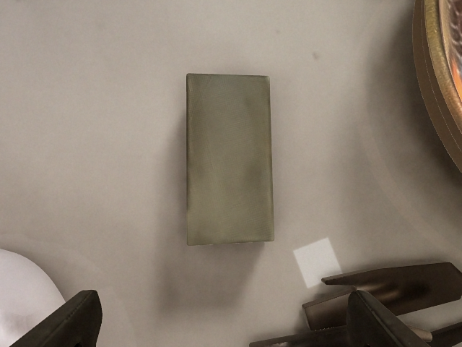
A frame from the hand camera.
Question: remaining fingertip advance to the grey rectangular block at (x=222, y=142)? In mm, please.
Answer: 99 mm.

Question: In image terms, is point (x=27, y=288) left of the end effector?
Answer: Yes.

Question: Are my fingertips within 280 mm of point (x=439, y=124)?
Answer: Yes.

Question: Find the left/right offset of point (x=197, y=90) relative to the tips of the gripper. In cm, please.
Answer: Left 1.8 cm.

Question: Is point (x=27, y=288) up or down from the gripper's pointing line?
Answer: Down.

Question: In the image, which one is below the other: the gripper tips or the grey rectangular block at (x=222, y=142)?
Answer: The gripper tips.

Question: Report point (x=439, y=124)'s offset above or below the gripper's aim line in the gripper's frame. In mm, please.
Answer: Up 25 mm.

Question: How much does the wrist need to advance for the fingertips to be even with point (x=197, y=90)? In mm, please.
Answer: 119 mm.

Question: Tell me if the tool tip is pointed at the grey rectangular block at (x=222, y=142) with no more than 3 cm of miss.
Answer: Yes.

